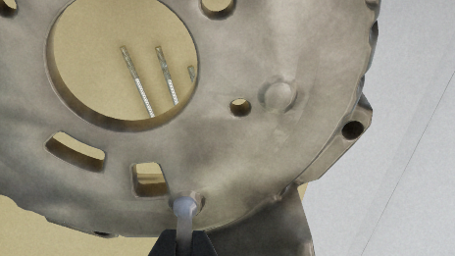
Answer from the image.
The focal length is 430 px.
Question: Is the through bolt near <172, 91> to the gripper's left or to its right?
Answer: left

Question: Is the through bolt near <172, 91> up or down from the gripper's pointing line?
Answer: down

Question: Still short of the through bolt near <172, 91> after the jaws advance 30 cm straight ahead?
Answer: nope

